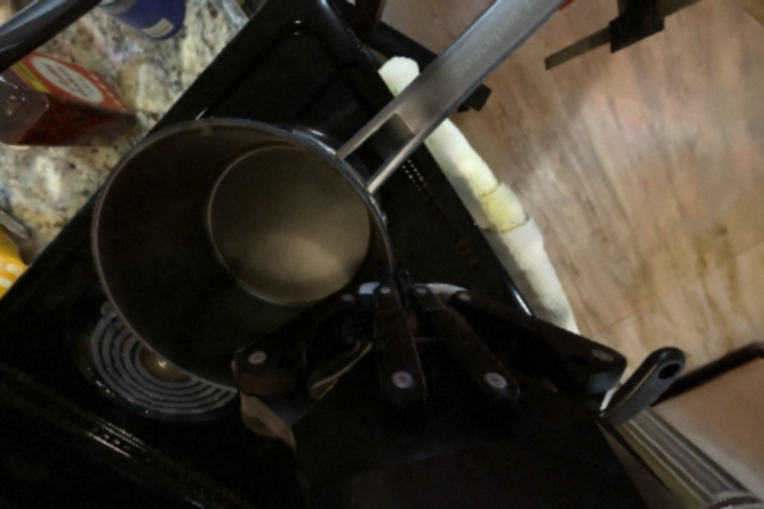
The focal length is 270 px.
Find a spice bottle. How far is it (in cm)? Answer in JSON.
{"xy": [57, 107], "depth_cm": 20.8}
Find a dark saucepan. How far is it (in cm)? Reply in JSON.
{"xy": [279, 222], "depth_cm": 25.5}
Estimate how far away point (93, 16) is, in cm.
25.8
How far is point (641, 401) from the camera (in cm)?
24.1
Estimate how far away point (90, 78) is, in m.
0.253
